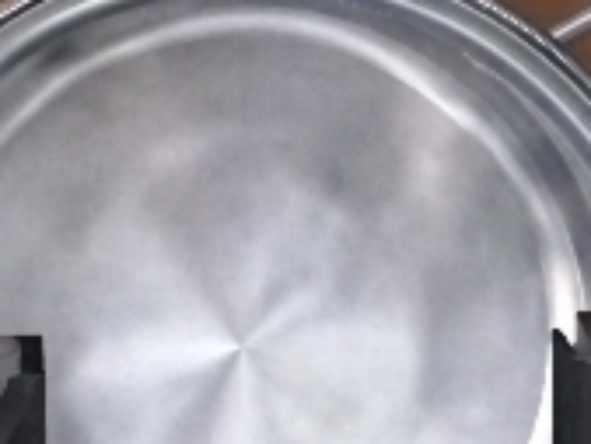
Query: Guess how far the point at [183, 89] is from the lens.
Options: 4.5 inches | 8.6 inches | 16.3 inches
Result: 8.6 inches
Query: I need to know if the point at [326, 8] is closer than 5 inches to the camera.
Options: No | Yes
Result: No
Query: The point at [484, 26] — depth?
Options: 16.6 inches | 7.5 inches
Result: 7.5 inches
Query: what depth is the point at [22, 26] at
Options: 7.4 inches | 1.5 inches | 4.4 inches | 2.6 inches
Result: 7.4 inches
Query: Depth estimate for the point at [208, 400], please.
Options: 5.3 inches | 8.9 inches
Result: 8.9 inches
